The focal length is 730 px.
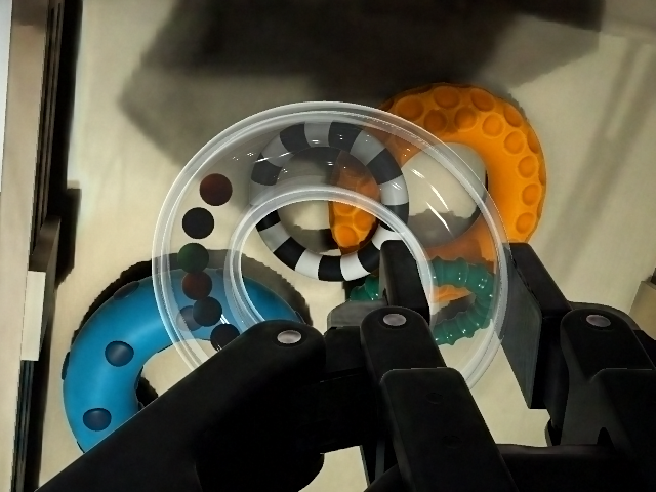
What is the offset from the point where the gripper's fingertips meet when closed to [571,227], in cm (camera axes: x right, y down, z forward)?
(7.6, -1.6, 14.5)

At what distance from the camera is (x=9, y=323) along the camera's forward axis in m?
0.220

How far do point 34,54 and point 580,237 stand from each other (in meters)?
0.232

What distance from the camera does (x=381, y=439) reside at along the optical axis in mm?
107

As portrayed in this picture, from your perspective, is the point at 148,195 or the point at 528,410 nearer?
the point at 148,195

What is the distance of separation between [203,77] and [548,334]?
16.6 cm

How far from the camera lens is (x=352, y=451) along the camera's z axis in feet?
1.096

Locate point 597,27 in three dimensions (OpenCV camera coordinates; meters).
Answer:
(0.105, -0.086, 0.286)

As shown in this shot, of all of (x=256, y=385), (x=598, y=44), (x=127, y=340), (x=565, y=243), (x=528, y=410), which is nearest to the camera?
(x=256, y=385)

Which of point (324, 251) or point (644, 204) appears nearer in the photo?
point (324, 251)

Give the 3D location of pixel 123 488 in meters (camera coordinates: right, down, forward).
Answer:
(-0.024, 0.029, 0.087)

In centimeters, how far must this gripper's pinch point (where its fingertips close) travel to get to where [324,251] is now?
12.5

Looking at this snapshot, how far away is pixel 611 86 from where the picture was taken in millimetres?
297

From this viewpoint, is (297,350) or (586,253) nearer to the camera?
(297,350)

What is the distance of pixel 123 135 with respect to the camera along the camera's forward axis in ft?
0.847

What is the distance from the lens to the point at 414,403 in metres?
0.096

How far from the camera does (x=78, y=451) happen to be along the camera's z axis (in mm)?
300

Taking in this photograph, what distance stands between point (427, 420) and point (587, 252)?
0.835 feet

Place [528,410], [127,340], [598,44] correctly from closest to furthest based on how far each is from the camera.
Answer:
1. [127,340]
2. [598,44]
3. [528,410]

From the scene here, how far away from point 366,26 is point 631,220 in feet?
0.497

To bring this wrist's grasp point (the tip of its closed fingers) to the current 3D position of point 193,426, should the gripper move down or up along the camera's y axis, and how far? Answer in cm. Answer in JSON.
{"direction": "down", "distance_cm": 1.7}

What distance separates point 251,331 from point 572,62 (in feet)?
0.714

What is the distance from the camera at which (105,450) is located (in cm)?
9.4

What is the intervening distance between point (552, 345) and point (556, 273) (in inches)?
7.85

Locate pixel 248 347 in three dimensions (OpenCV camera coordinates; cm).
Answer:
(-1.3, 1.6, 11.8)

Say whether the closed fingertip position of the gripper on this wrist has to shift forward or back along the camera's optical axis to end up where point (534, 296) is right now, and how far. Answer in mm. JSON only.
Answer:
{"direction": "back", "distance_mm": 31}

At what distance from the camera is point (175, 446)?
0.094m
